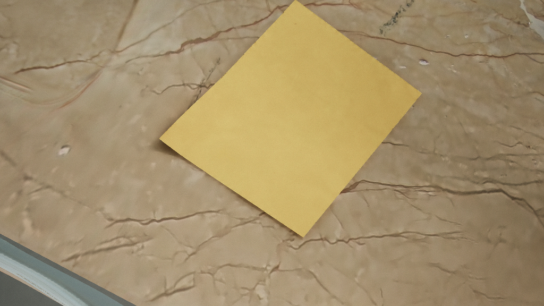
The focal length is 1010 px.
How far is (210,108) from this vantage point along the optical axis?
34.99 inches

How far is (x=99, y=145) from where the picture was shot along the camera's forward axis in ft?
2.92

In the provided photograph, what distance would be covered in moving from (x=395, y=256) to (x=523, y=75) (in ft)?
0.65

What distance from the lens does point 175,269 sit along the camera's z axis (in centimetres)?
86.7

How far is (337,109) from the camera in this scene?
88.9 cm

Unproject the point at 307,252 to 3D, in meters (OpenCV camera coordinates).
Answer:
(0.031, 0.085, 0.866)

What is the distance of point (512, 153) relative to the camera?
34.53 inches

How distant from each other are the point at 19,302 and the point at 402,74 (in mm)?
934

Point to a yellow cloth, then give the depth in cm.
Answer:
(330, 92), 89.2 cm

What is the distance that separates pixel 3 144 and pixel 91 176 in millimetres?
84

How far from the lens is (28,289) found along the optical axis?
1614 millimetres

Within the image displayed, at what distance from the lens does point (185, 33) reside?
2.982ft

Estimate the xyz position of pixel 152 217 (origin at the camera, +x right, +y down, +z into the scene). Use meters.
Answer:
(-0.103, 0.055, 0.876)

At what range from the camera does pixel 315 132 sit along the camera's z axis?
2.903 ft

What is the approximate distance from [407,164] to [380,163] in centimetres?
2.3
